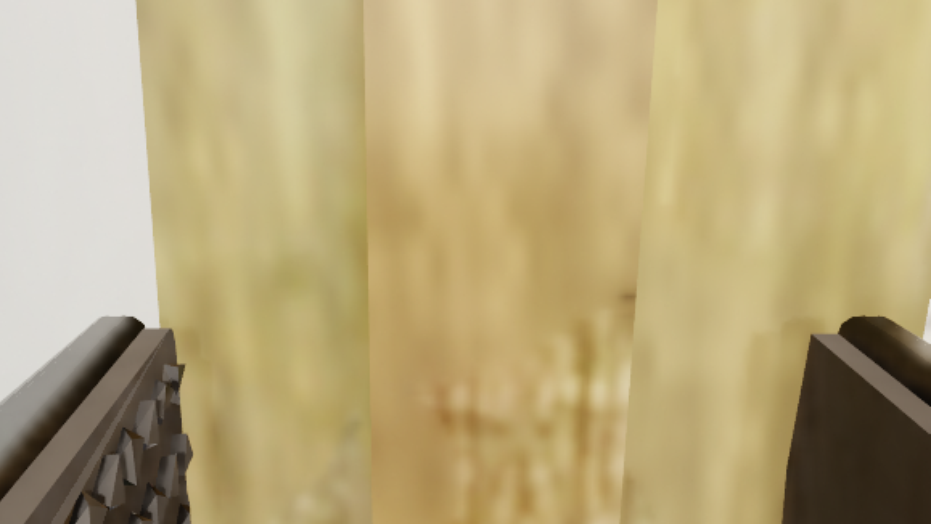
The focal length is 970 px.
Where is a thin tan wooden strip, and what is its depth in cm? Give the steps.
Location: (488, 378)
Opposite edges: (368, 313), (634, 313)
Size in pixels = 634 - 368 = 266 px
Real size ≈ 2.2 cm
Depth = focal length · real size / size in pixels = 970 · 2.2 / 266 = 8.0 cm
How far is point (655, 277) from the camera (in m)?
0.083
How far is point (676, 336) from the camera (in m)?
0.085
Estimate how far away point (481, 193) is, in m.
0.077
